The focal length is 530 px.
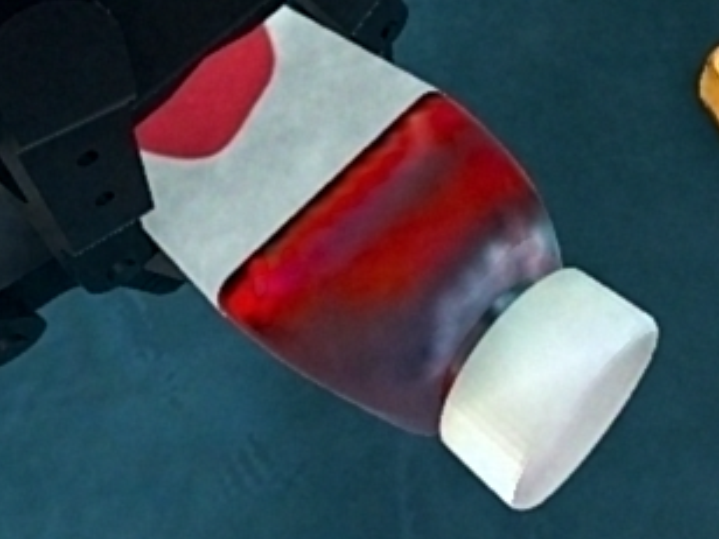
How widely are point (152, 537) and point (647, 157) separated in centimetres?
27.2

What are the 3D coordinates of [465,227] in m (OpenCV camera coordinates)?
(0.019, -0.007, 0.080)

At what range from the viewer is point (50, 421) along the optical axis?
283 mm

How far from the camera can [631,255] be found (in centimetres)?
21.6

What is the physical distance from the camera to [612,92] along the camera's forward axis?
0.26 m

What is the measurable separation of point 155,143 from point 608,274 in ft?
0.60

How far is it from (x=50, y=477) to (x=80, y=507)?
0.069 feet

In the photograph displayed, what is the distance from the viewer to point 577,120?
25.5cm

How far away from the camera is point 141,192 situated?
87mm

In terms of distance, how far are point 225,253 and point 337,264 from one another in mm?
19

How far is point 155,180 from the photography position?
109 millimetres

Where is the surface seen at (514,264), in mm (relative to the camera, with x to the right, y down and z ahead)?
(26, -1, 80)

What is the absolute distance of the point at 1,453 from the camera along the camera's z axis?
0.932ft

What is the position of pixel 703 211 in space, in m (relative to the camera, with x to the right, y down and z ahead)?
(0.165, -0.028, 0.212)

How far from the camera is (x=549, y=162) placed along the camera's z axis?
0.822ft

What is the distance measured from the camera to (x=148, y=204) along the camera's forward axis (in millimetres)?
91
